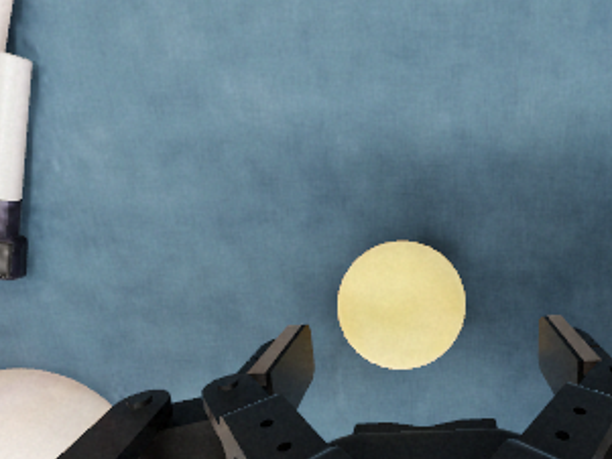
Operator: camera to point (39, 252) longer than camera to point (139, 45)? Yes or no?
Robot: yes
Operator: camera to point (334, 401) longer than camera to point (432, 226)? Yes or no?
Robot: yes
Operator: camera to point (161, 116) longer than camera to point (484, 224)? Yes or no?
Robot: yes
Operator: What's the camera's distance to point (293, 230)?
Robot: Maybe 230 mm.
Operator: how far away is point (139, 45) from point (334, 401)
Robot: About 217 mm.
